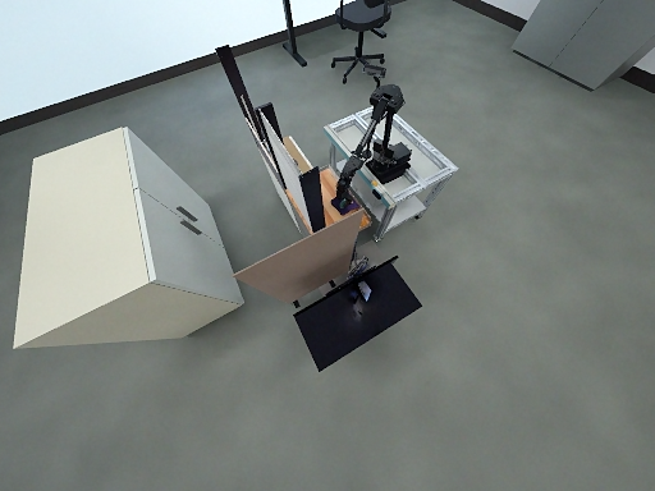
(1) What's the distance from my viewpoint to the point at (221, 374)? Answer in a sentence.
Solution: Relative to the camera, the point at (221, 374) sits at a depth of 1.131 meters.
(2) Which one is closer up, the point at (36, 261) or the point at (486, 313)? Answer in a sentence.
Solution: Weighing the point at (36, 261) against the point at (486, 313) for camera distance, the nearer is the point at (36, 261).
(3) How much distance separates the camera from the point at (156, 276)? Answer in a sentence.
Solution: From the lens, the point at (156, 276) is about 0.643 meters away.
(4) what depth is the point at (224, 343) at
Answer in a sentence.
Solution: Seen from the camera, the point at (224, 343) lies at a depth of 1.195 meters.
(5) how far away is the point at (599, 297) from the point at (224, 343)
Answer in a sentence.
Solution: The estimated distance from the point at (599, 297) to the point at (224, 343) is 2.343 meters.
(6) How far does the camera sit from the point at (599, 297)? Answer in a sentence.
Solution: Relative to the camera, the point at (599, 297) sits at a depth of 1.200 meters.
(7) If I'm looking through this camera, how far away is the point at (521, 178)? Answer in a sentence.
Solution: In camera coordinates, the point at (521, 178) has a depth of 1.577 meters.
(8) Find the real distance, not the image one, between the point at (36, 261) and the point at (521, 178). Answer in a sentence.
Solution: A straight line from the point at (36, 261) to the point at (521, 178) would be 2.819 meters long.
